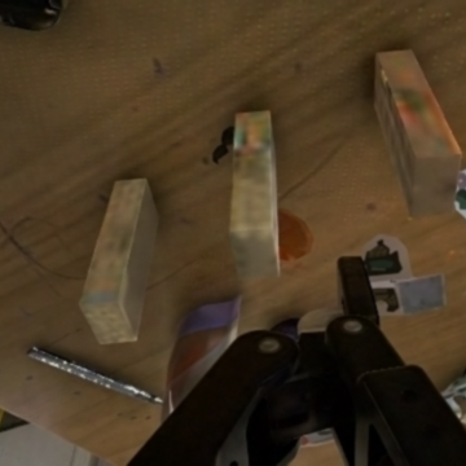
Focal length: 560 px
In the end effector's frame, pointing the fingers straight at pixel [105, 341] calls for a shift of 11.2 cm left and 4.6 cm down.
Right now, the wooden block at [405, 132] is 5.0 cm from the gripper tips.
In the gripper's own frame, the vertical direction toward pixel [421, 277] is down.
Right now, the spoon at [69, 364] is 26.4 cm from the gripper tips.
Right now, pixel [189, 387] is 16.1 cm from the gripper tips.
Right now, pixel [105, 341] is 12.9 cm from the gripper tips.
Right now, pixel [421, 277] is 15.8 cm from the gripper tips.
